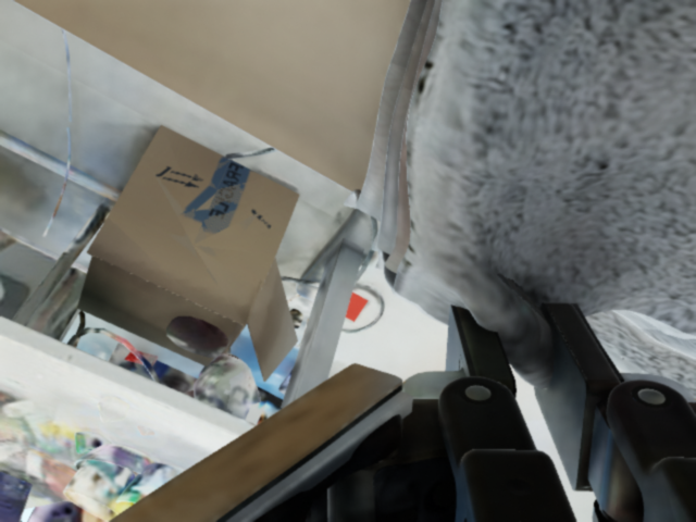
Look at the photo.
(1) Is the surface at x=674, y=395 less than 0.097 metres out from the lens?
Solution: No
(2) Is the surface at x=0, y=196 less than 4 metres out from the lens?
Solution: Yes
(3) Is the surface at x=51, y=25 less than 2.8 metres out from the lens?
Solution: Yes
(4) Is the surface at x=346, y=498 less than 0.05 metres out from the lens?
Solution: No
